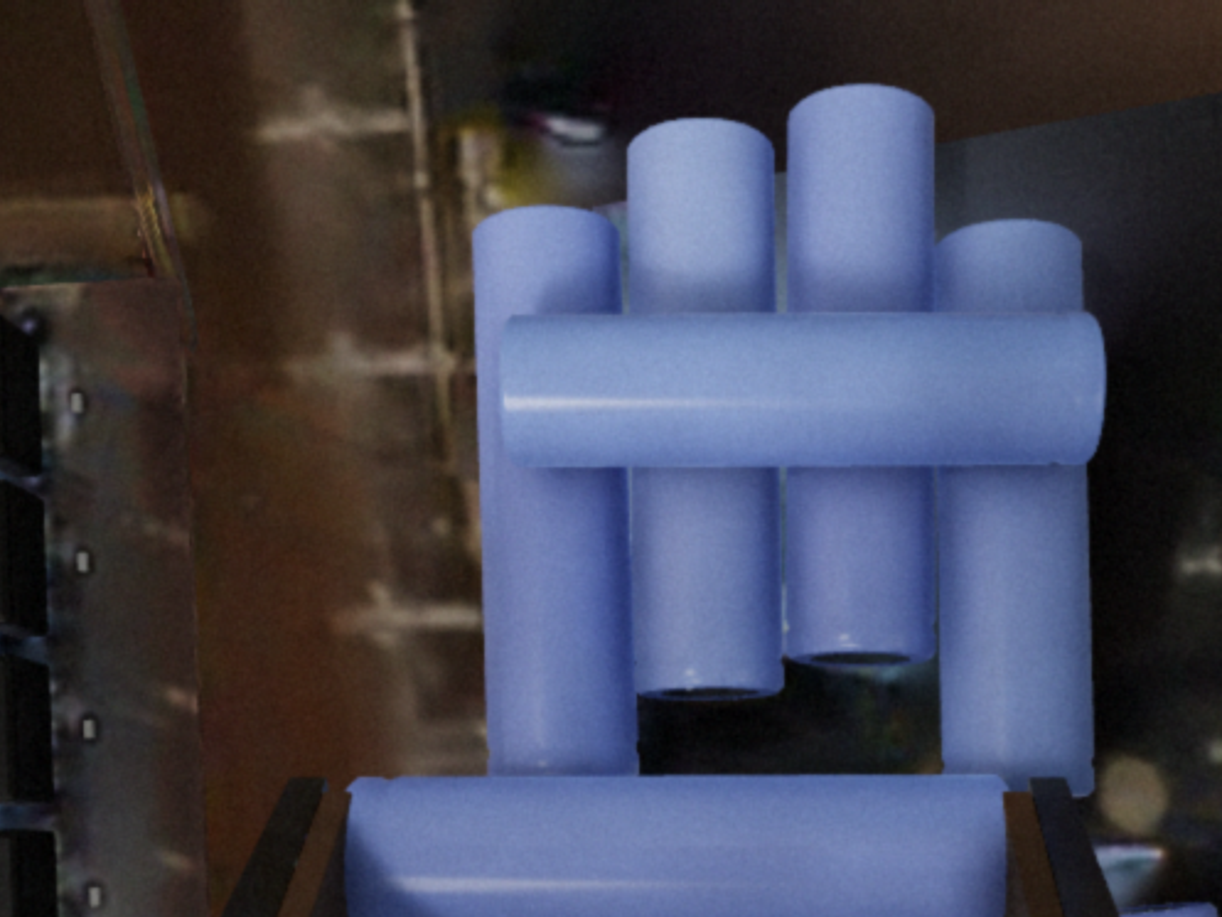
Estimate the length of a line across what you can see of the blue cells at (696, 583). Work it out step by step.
Physical size ≈ 1.8 cm
Edges: (632, 583), (781, 583)
Size in pixels = 781 - 632 = 149 px
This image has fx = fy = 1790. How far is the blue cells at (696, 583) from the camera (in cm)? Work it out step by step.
Distance = focal length · physical size / size in pixels = 1790 · 1.8 / 149 = 21.6 cm
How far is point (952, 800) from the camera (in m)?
0.179
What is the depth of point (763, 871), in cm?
17.6
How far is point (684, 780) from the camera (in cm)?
18.3
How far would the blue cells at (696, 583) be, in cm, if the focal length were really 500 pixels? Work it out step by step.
Distance = focal length · physical size / size in pixels = 500 · 1.8 / 149 = 6.0 cm
